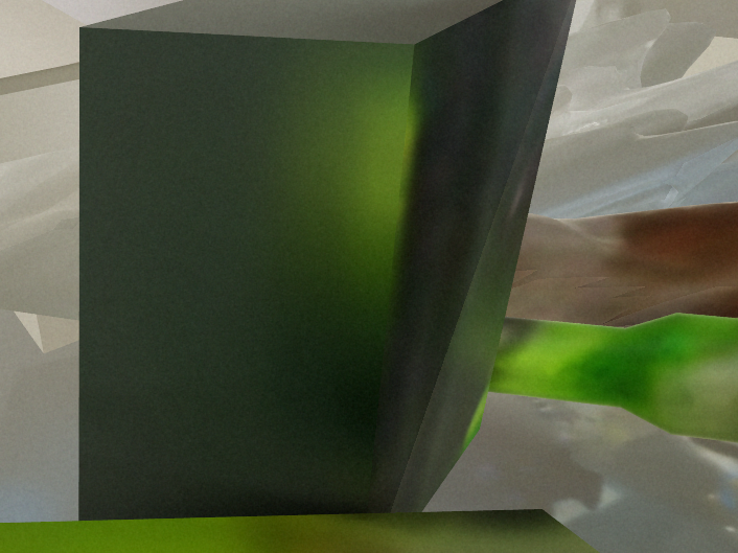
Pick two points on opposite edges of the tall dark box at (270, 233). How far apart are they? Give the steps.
Physical size ≈ 7.7 cm
Opposite edges: (79, 233), (523, 234)
Apparent size = √((523 - 79)² + (234 - 233)²) = 444 px
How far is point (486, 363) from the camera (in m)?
0.218
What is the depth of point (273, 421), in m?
0.183
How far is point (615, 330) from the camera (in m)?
0.227
